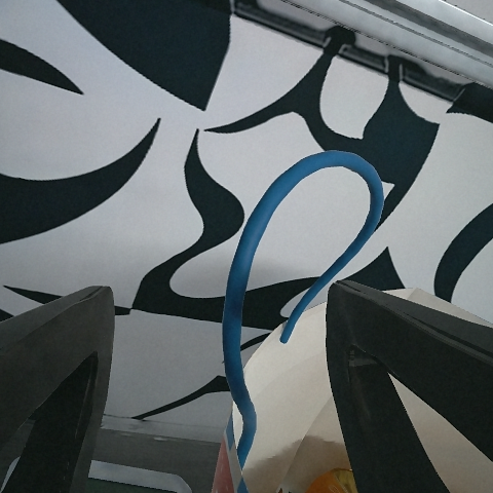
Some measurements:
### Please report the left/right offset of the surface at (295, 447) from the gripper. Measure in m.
Close to 0.066 m to the right.

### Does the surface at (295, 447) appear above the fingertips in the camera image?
No.

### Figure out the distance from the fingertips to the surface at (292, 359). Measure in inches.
Approximately 5.8 in.

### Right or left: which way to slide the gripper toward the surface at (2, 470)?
Left, I think.

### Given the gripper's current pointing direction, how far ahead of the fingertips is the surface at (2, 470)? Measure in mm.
150 mm along the approach axis.

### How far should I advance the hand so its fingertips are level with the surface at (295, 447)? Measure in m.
Looks like 0.152 m.

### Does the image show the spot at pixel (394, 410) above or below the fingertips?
In the image, the spot at pixel (394, 410) is below the fingertips.

